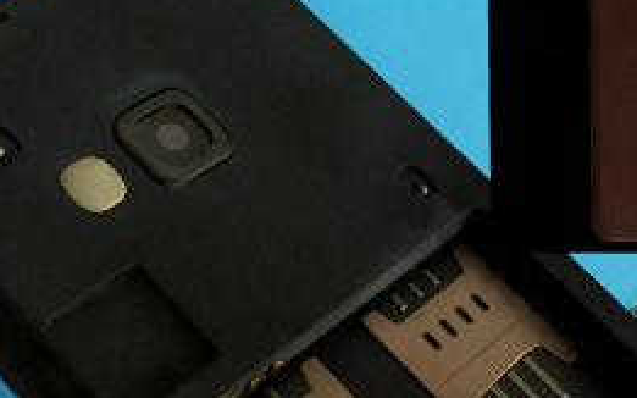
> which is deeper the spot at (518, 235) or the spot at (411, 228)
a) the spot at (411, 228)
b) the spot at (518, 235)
a
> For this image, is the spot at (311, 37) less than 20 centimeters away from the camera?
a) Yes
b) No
a
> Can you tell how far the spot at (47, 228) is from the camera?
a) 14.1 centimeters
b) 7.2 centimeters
a
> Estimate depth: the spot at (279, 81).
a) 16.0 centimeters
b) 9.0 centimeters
a
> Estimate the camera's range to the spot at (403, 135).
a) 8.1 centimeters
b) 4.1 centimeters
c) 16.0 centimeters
c
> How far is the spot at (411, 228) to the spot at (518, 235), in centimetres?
2.8 centimeters
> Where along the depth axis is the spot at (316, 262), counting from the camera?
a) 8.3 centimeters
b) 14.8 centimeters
b
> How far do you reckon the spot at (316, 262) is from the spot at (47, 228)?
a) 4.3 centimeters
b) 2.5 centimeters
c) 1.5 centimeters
b
